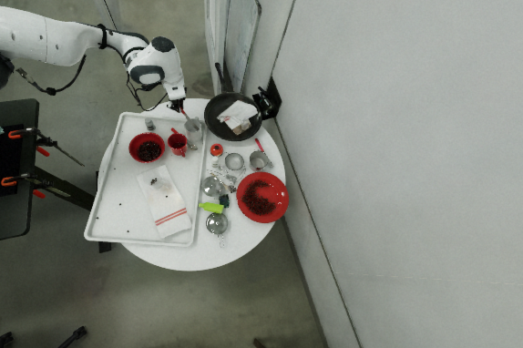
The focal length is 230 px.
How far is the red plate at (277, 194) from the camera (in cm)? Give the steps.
Physical span ≈ 26.0 cm
Edges: (235, 197), (288, 197)
Apparent span = 288 − 235 = 53 px
Distance = focal length × physical span / apparent span = 230 × 26.0 / 53 = 112.8 cm
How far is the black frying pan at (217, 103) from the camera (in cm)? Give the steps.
Physical span ≈ 26.4 cm
Edges: (206, 124), (240, 93)
Apparent span = √((240 − 206)² + (124 − 93)²) = 46 px
Distance = focal length × physical span / apparent span = 230 × 26.4 / 46 = 132.0 cm
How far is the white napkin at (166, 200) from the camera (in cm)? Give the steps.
Physical span ≈ 14.7 cm
Edges: (149, 207), (180, 195)
Apparent span = √((180 − 149)² + (207 − 195)²) = 33 px
Distance = focal length × physical span / apparent span = 230 × 14.7 / 33 = 102.5 cm
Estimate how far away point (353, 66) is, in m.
0.779
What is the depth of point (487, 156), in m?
0.485
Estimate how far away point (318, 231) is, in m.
1.263
